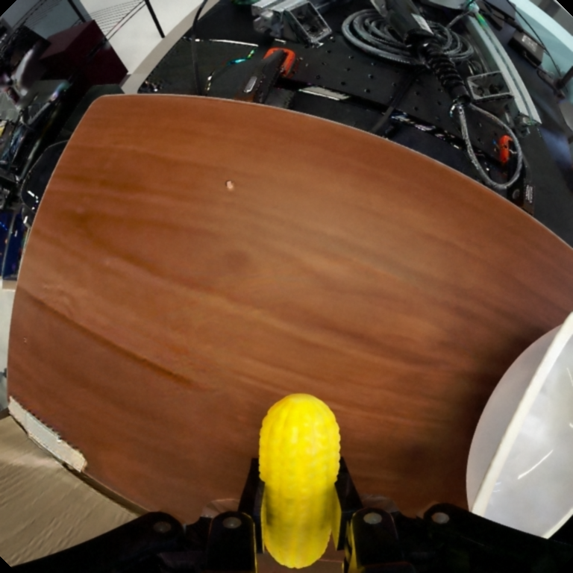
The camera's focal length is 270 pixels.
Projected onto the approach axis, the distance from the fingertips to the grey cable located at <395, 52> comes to 71 millimetres.
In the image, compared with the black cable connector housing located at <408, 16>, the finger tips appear lower.
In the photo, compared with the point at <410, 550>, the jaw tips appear higher.
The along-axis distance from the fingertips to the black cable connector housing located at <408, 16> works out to 35 millimetres.
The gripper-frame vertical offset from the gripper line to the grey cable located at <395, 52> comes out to 337 millimetres up.
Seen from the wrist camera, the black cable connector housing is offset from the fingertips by 124 millimetres to the right.
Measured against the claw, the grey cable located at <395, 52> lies right.
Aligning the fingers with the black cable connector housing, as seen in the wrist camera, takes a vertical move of 369 millimetres up.
